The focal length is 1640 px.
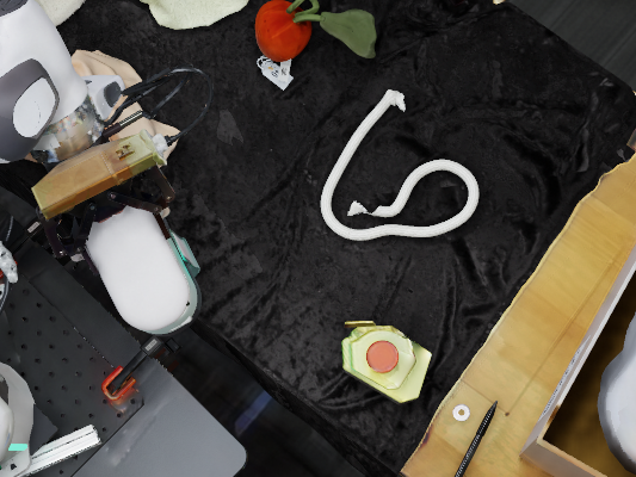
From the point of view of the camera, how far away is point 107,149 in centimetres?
172.2

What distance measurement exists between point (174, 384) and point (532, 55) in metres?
0.652

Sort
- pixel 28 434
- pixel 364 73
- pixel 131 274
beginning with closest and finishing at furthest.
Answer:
1. pixel 131 274
2. pixel 28 434
3. pixel 364 73

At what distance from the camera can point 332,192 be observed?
2.174 meters

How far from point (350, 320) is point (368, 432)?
149 millimetres

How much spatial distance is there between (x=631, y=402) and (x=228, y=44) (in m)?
0.769

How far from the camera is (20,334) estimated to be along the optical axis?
2129mm

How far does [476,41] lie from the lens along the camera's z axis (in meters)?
2.212

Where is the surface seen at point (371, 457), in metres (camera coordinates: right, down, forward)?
(0.071, 0.288, 2.150)

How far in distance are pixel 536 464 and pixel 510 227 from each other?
31.5cm

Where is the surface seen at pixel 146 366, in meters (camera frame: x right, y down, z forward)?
(-0.223, 0.166, 2.127)

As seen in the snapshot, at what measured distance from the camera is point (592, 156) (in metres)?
2.177

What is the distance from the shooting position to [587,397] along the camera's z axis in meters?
2.118

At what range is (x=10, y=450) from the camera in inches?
78.96

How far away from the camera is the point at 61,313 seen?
2145 mm

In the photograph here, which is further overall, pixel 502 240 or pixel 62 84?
pixel 502 240

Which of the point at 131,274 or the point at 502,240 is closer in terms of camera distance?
the point at 131,274
